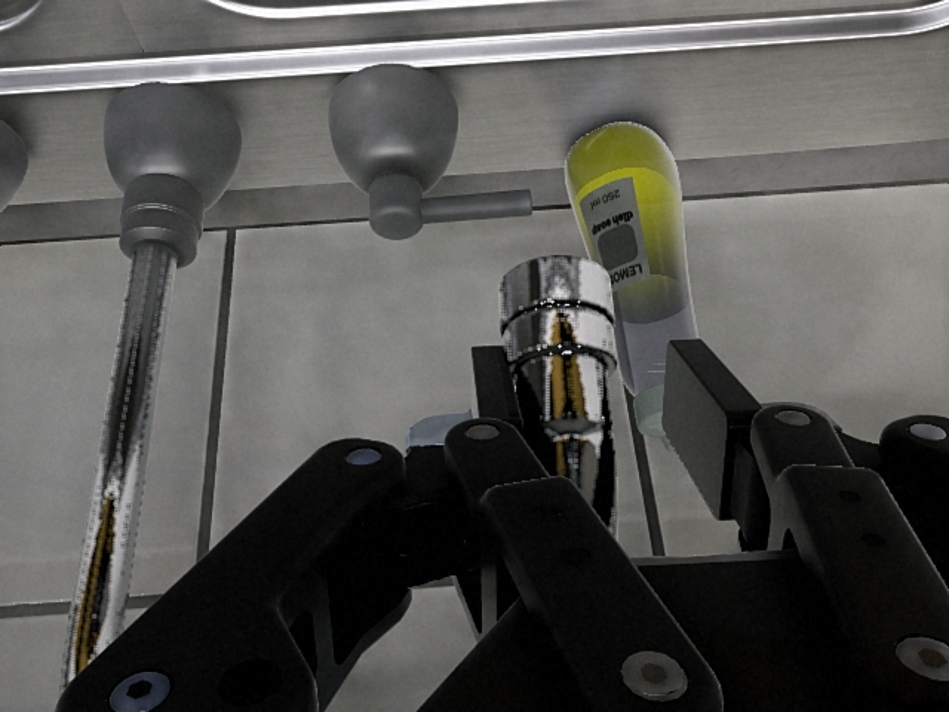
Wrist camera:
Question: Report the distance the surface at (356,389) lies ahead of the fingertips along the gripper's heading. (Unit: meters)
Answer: 0.211 m from the fingertips.

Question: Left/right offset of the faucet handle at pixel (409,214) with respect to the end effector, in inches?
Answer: That's 1.6 in left.

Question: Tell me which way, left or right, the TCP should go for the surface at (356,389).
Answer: Left, that's it.

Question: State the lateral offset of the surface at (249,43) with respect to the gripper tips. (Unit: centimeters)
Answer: 10.7 cm left or so.

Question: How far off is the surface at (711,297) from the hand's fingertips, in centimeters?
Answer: About 27.0 cm from the surface at (711,297).

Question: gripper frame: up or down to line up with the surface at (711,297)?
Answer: In the gripper frame, the vertical direction toward the surface at (711,297) is down.

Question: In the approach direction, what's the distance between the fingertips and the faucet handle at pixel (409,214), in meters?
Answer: The faucet handle at pixel (409,214) is 0.182 m ahead.

